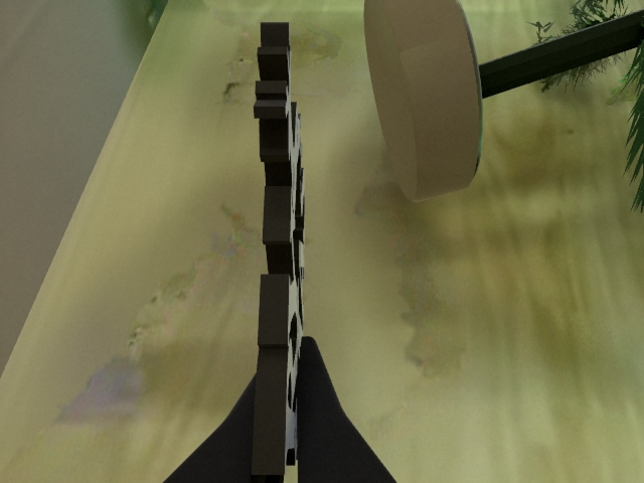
the spot at column 554, row 55 z distance from camera = 169 mm
camera-to-small green artificial tree at column 415, row 60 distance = 143 mm
more distant of the spot at column 278, row 356 / the spot at column 383, row 124 = the spot at column 383, row 124
camera depth of the spot at column 230, row 446 = 79 mm
